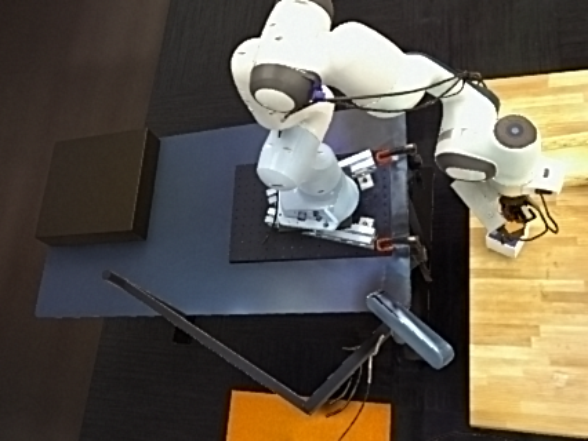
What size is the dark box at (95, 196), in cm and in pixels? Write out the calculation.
Real size ≈ 36.3 cm
Edges: (89, 245), (105, 133)
Size in pixels = √((105 - 89)² + (245 - 133)²) = 113 px
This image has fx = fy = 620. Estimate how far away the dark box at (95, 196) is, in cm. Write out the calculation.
Distance = focal length · real size / size in pixels = 620 · 36.3 / 113 = 199.2 cm
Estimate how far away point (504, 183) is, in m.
1.171
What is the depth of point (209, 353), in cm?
248.6
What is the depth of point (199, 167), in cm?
192.6
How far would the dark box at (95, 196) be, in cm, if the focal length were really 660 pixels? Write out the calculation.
Distance = focal length · real size / size in pixels = 660 · 36.3 / 113 = 212.0 cm
